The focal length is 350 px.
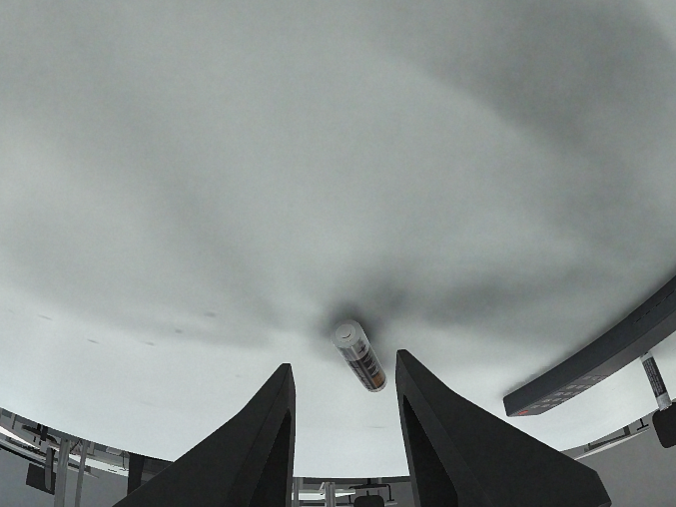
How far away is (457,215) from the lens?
78 mm

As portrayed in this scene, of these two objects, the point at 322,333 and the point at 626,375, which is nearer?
the point at 322,333

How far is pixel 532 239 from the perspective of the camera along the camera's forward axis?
85 millimetres

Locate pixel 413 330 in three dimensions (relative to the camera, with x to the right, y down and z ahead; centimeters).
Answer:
(2.6, 2.7, 11.6)

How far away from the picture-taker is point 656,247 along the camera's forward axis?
0.293 feet

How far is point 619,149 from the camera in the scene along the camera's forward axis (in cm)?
6.3

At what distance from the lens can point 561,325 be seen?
0.123 m

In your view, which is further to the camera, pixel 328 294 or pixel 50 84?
pixel 328 294

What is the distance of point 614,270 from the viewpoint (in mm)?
98

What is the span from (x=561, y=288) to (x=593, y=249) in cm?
2.0

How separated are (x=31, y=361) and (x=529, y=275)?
254mm

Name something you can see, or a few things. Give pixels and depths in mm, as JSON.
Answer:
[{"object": "dark grey remote control", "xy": [618, 340], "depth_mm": 123}, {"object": "battery", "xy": [350, 340], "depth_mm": 103}]

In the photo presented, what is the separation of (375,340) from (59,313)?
124 millimetres

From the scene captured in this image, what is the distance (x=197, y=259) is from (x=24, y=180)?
0.053 m

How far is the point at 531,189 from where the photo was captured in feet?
0.238

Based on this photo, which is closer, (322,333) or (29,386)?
(322,333)

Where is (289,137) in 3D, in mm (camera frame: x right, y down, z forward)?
(-9, -22, 63)

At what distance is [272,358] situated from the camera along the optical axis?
0.128 metres
